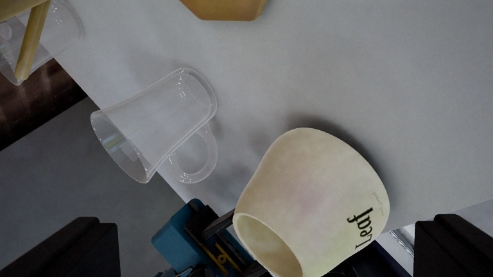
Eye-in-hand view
Operator: Where is the flower pot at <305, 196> left-right relative to the gripper fingers, and how far? Round it. Tell me briefly.
Robot: Maybe 3 cm right.
Operator: what's the in-plane offset to the clear mug at <177, 102> from the tool tip's line
Round it. Tell me briefly.
Robot: Translate 8 cm left and 0 cm up.
Operator: What is the depth gap between the gripper fingertips and the clear mug at <177, 102>, along the approach direction only? Round it. Tell me briefly.
Robot: That'd be 34 cm.
Operator: Find: distance between gripper tips and the point at <347, 33>. Round it. Tell me briefly.
Robot: The fingertips are 24 cm from the point at <347, 33>.
Operator: distance left right from fingers to the point at <369, 224>? Round it. Tell me briefly.
Robot: Roughly 8 cm right for the point at <369, 224>.
Operator: How much does the wrist need to advance for the fingertips to be even with the flower pot? Round it. Tell me briefly.
Robot: That'd be 23 cm.
Operator: Please find the distance between the point at <292, 201> and the gripper's fingertips. Round it. Tell me briefly.
Robot: Something like 24 cm.
Operator: I need the approach-axis distance from the fingertips to the point at <369, 224>. Round it. Tell me briefly.
Robot: 24 cm along the approach axis.
